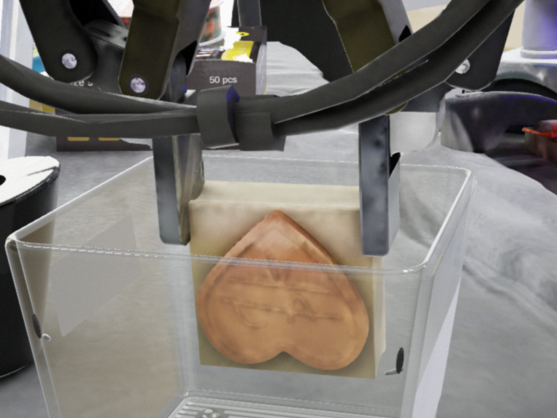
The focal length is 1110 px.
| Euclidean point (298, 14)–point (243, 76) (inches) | 31.9 |
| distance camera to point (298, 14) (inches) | 58.9 |
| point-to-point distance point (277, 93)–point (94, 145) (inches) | 10.2 |
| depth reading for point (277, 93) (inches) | 37.1 |
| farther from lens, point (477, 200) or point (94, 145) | point (94, 145) |
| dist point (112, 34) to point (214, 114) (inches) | 4.0 |
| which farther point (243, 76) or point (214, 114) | point (243, 76) |
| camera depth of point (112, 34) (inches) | 11.4 |
